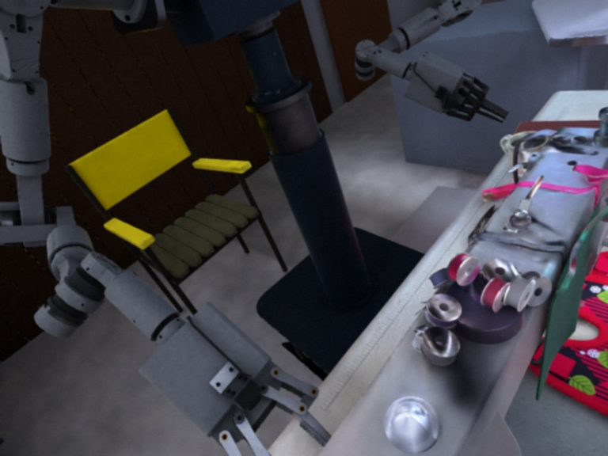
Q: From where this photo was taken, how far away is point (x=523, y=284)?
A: The depth is 0.21 meters.
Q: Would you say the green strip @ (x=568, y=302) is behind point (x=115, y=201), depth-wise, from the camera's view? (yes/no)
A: no
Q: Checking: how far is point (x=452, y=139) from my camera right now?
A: 1.96 meters, roughly.
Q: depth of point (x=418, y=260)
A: About 1.28 meters from the camera.
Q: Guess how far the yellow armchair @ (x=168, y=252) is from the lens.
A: Estimated at 1.51 meters.
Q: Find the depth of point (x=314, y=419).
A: Roughly 0.38 meters.
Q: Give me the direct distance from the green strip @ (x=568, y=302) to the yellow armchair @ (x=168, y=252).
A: Roughly 1.43 meters.
